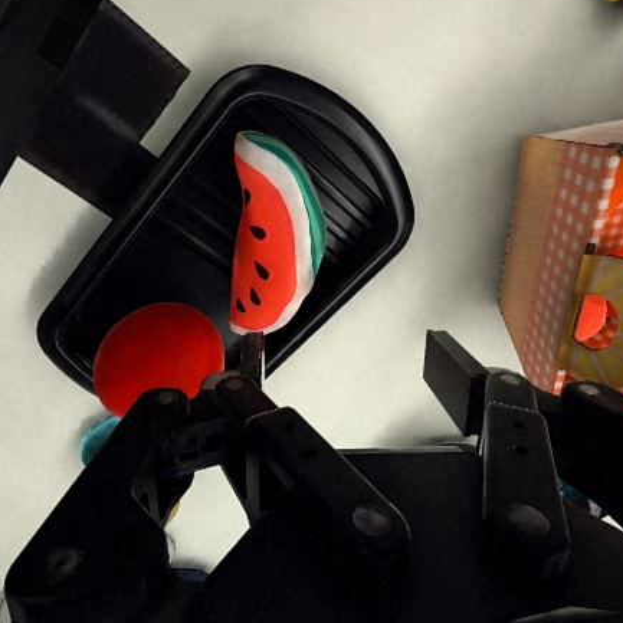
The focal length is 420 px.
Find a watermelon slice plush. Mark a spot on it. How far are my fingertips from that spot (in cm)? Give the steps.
Where the fingertips would meet: at (342, 348), depth ≈ 17.0 cm
Watermelon slice plush: at (268, 230), depth ≈ 23.5 cm
Ahead = object depth - fingertip depth = 23.5 - 17.0 = 6.5 cm
Right of the fingertips ≈ -3.1 cm
Down from the fingertips ≈ -5.5 cm
Total distance = √(ahead² + right² + down²) = √(6.5² + (-3.1)² + (-5.5)²) = 9.1 cm
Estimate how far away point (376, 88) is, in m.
0.249
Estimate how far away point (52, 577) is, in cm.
6.3
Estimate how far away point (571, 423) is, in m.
0.110
